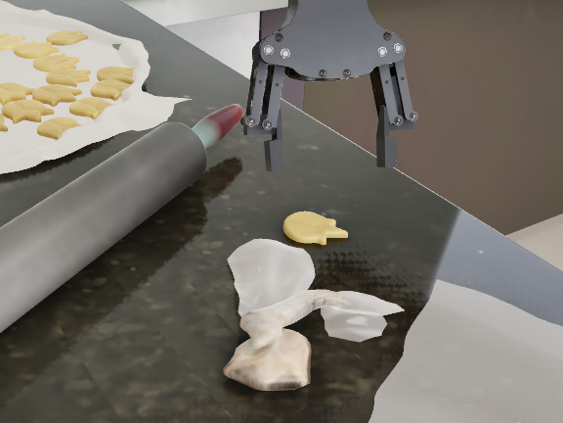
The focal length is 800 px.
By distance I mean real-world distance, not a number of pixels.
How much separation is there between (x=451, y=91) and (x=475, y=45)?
106 millimetres

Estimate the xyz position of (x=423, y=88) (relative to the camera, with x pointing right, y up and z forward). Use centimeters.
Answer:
(29.2, 25.2, 165.1)

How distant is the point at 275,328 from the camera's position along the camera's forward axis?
43.0 cm

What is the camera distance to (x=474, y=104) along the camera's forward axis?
5.798 feet

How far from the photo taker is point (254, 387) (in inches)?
16.48

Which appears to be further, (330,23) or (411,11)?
(411,11)

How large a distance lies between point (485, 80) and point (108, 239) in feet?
4.580

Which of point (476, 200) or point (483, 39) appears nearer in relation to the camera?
point (483, 39)

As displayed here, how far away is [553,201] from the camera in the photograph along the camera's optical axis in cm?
213.7

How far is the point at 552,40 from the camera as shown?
5.978 ft

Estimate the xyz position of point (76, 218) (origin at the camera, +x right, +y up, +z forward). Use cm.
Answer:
(-12.5, -0.4, 48.4)

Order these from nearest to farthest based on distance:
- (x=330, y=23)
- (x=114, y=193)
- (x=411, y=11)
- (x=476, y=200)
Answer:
(x=330, y=23) < (x=114, y=193) < (x=411, y=11) < (x=476, y=200)

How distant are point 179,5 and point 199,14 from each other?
0.129 feet

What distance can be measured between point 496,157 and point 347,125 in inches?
19.71

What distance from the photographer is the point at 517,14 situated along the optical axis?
5.617ft

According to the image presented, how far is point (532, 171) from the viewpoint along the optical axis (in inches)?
79.38

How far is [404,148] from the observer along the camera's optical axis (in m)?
1.701
